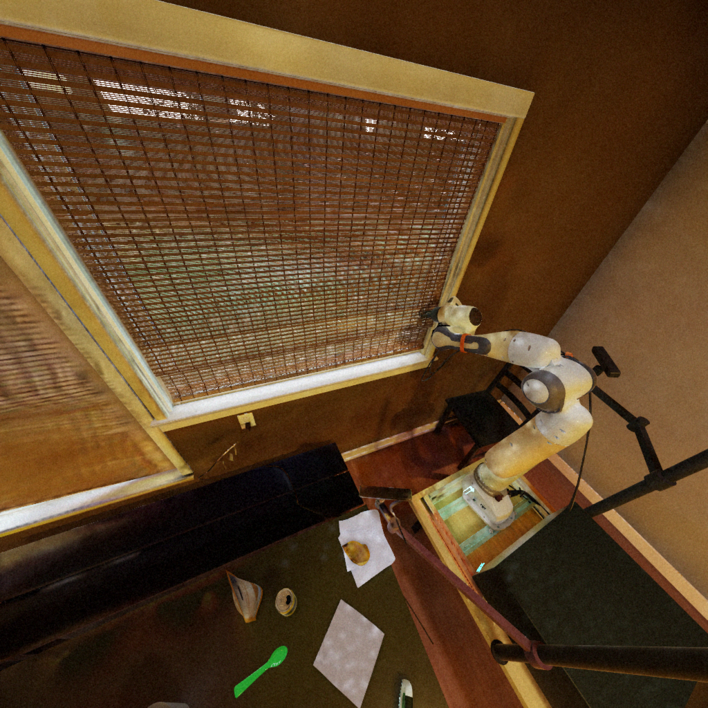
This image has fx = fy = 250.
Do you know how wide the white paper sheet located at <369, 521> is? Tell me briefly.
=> Somewhere near 6.9 inches.
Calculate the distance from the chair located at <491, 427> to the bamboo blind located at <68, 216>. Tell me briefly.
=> Looks like 90.1 inches.
